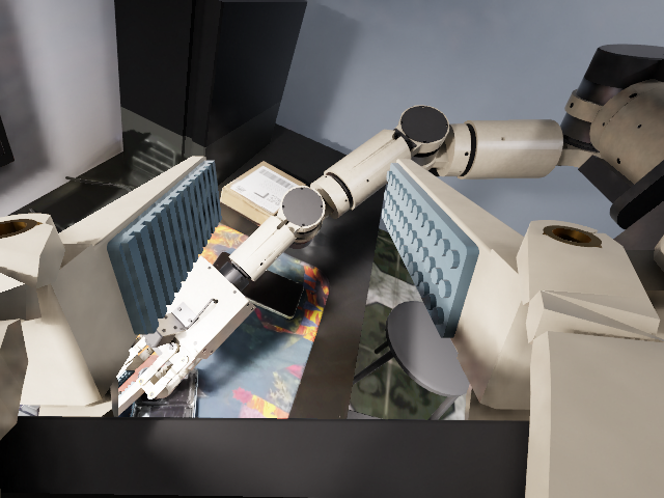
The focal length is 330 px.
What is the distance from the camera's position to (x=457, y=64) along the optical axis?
161.3 cm

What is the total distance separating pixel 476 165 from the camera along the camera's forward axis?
0.550 m

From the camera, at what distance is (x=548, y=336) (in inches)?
1.03

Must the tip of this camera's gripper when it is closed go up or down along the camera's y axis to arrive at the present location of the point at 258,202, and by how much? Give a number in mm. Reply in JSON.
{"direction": "up", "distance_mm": 78}

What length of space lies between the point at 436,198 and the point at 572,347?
48 millimetres

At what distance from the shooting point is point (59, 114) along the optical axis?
1.723ft

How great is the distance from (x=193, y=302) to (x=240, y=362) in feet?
0.534

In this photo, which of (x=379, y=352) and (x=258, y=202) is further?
(x=379, y=352)

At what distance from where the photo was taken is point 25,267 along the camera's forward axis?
31 millimetres

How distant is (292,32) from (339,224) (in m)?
0.453

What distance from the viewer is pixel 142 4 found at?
0.475m

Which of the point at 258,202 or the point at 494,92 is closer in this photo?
the point at 258,202

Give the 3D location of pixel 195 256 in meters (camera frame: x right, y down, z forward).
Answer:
(-0.034, 0.002, 0.079)

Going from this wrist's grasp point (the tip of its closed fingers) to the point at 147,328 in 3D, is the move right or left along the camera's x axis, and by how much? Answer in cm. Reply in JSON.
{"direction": "left", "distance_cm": 2.3}

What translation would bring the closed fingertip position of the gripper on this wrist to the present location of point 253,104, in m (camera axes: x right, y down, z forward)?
(-0.168, -0.304, 0.613)

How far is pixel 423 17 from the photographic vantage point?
4.997 ft

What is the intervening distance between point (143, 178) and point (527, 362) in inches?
30.34

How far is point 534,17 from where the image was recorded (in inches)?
57.48

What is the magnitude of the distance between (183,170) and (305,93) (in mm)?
1939

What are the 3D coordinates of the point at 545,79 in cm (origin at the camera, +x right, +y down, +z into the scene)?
(97.9, -78.5, 158.8)

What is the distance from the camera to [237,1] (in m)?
0.485

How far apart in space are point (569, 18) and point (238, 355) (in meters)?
1.863

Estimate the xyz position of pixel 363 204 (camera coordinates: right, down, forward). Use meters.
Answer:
(0.084, -0.123, 0.918)

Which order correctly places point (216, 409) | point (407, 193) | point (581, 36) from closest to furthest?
point (407, 193) → point (216, 409) → point (581, 36)

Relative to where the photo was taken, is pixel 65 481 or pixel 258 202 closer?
pixel 65 481

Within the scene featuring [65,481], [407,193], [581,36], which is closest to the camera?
[65,481]

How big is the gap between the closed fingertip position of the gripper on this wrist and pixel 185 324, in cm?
29.7
